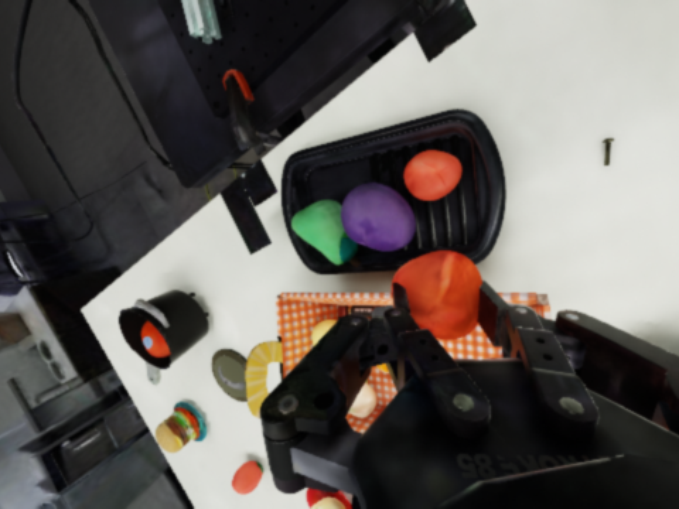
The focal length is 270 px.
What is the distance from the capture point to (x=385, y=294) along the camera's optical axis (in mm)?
239

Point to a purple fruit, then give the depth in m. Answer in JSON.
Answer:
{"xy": [381, 208], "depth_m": 0.260}

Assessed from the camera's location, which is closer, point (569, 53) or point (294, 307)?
point (569, 53)

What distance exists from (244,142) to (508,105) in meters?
0.285

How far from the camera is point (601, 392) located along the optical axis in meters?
0.089

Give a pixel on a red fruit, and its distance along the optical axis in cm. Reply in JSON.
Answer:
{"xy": [446, 299], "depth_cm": 13.2}

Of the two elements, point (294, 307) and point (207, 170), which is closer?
point (294, 307)

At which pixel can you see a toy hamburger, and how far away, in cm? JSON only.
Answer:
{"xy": [166, 439], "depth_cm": 58.7}

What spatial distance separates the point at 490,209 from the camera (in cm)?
24.6

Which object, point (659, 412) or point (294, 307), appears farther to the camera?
point (294, 307)

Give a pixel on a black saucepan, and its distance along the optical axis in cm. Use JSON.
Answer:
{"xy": [181, 310], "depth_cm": 48.8}

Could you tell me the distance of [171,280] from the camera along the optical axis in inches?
22.11

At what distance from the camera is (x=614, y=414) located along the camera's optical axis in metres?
0.062

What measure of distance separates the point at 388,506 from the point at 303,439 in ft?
0.100

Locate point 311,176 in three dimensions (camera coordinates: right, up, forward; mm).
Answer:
(-31, 102, 359)

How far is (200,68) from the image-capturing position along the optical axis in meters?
0.396

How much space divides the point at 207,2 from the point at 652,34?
456 mm

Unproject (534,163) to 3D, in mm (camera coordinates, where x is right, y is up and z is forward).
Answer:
(191, 89, 242)

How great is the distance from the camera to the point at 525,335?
0.088 meters

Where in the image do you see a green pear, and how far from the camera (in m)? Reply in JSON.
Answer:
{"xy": [331, 232], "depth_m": 0.306}

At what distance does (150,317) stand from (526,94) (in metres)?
0.567

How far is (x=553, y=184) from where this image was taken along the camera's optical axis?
23.8 cm
